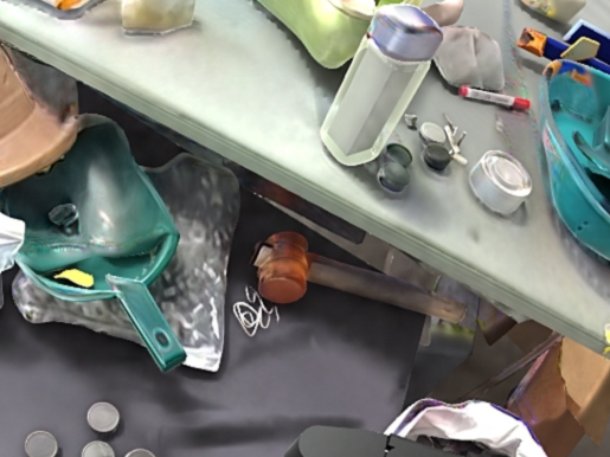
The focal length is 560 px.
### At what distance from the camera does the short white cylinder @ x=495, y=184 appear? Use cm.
60.7

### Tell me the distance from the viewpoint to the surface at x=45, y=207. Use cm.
58.8

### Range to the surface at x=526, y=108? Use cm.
79.5

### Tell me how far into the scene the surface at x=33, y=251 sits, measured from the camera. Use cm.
55.5

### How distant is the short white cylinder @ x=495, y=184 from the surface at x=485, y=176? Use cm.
1.6

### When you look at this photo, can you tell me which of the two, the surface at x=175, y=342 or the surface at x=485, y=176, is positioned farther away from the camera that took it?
surface at x=485, y=176

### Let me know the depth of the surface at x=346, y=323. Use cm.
70.6

